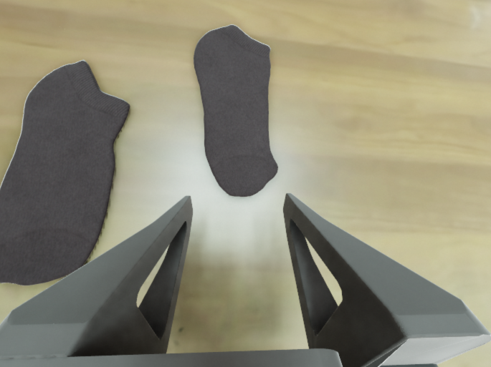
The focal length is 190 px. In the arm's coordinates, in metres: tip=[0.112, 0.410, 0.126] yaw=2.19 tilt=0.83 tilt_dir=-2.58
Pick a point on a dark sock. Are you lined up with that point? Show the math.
Dark sock: at (67, 187)
Spot straight below the gripper: (232, 206)
Offset right in the image ≈ -0.141 m
Offset up in the image ≈ 0.014 m
Image right, in the arm's axes = (cos(yaw), sin(yaw)) = (cos(2.19), sin(2.19)) = (-0.580, 0.814)
Image up, in the arm's axes = (-sin(yaw), cos(yaw)) = (-0.814, -0.580)
Move = offset right * image right + offset up * image up = -0.141 * (-0.580, 0.814) + 0.014 * (-0.814, -0.580) = (0.070, -0.123) m
New position = tip + move = (0.112, 0.410) + (0.070, -0.123) = (0.182, 0.287) m
Length of the move = sqrt(0.070^2 + (-0.123)^2) = 0.142 m
Lined up (within 0.02 m)? 0.142 >= 0.02, so no
